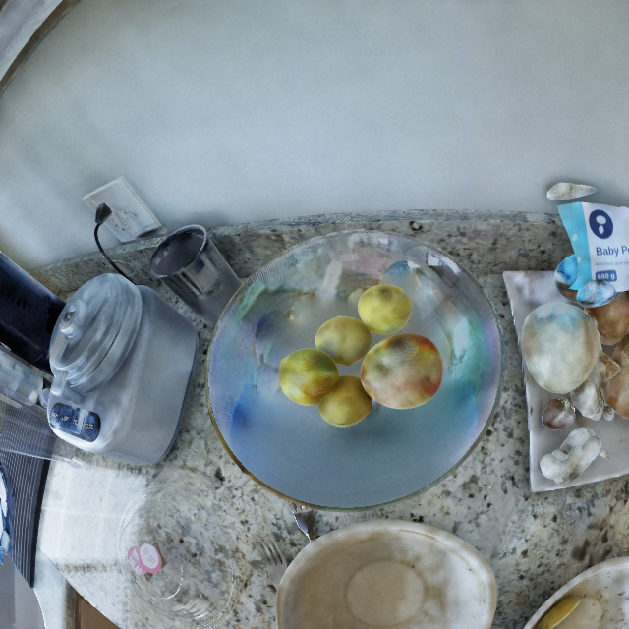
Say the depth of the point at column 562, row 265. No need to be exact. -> About 28 centimetres.
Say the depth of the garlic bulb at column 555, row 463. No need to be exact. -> About 21 centimetres.
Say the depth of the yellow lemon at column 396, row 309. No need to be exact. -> About 31 centimetres.
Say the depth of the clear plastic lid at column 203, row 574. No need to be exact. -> About 25 centimetres.
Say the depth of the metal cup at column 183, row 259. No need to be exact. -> About 43 centimetres.
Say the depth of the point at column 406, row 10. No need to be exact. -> About 15 centimetres.
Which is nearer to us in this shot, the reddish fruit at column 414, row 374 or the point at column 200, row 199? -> The reddish fruit at column 414, row 374.
